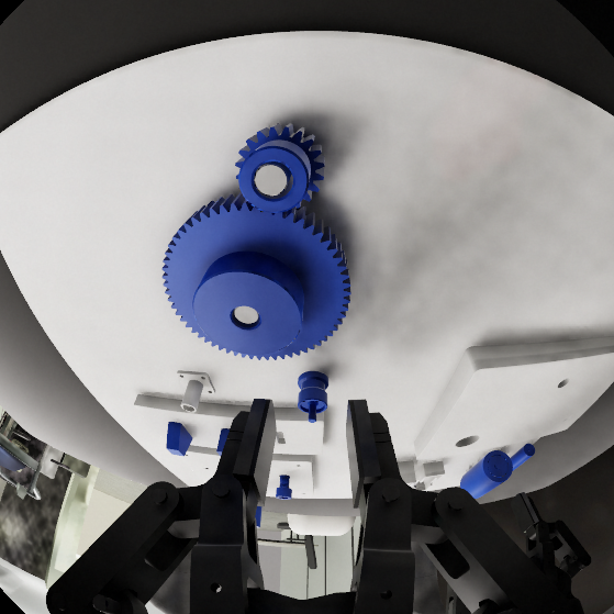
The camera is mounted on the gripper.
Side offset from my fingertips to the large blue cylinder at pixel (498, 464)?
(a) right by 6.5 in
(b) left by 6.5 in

(a)

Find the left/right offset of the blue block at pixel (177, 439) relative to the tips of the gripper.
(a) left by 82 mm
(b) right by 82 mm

(a)

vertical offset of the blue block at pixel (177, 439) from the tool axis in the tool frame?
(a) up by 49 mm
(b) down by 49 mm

(b)

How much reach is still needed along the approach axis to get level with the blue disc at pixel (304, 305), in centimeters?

0.8 cm

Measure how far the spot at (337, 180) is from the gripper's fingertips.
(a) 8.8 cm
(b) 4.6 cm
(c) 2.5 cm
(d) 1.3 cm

(a)

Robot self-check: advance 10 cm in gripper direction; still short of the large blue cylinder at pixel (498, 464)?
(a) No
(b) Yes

(a)

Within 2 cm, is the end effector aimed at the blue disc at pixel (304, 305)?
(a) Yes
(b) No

(b)

